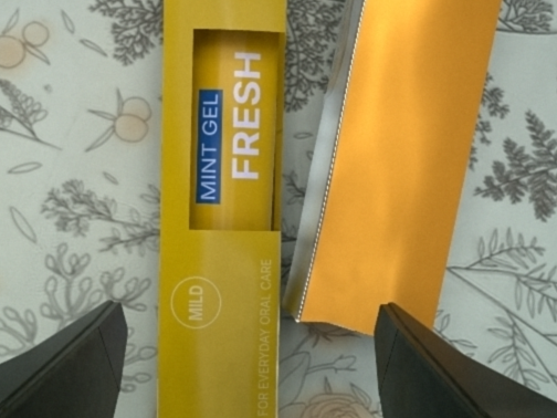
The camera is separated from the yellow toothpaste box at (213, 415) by 203 millimetres.
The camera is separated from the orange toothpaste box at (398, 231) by 190 millimetres.
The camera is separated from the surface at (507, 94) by 244 millimetres.
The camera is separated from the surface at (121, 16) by 235 millimetres.
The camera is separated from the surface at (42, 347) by 111 millimetres.
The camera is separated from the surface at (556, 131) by 245 millimetres.
